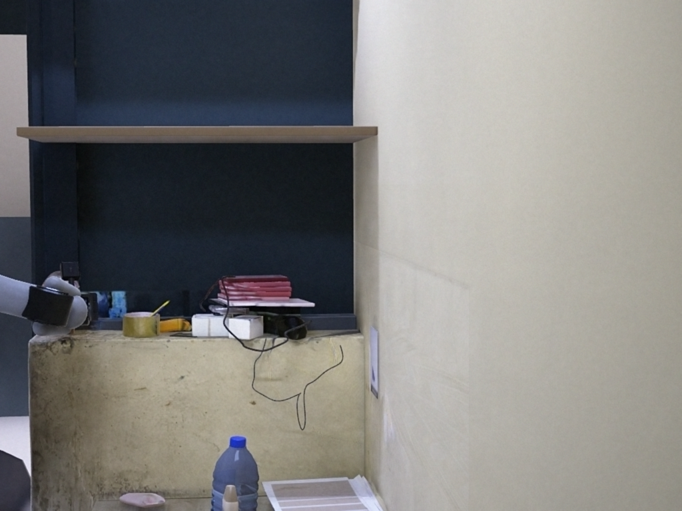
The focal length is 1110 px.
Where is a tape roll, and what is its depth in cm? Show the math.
Location: (143, 325)
Endpoints: (123, 325), (159, 325)
Span in the image = 159 - 123 = 36 px
Real span ≈ 8.6 cm
Distance = focal length × real span / span in the image = 1110 × 8.6 / 36 = 265.2 cm
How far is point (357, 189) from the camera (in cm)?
277.1
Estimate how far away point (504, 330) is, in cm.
136.2
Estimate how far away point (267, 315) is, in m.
2.733
